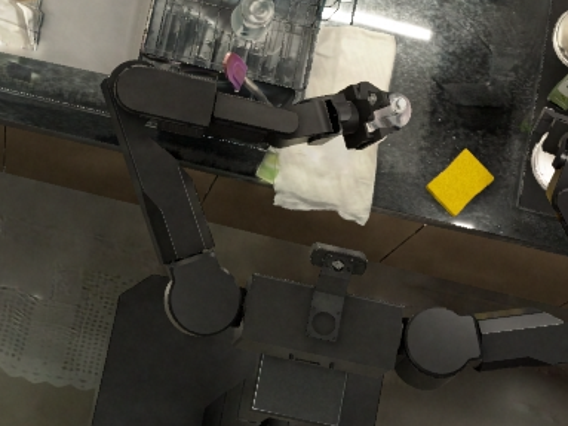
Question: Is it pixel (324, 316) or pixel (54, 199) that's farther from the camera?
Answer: pixel (54, 199)

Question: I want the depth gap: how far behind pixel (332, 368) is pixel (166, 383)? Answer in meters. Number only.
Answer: 0.86

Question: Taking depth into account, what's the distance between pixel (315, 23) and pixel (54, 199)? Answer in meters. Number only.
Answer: 1.09

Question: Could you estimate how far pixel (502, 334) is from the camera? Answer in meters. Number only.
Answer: 2.97

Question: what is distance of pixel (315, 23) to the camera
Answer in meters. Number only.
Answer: 3.23

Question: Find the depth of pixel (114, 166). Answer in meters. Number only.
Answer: 3.66

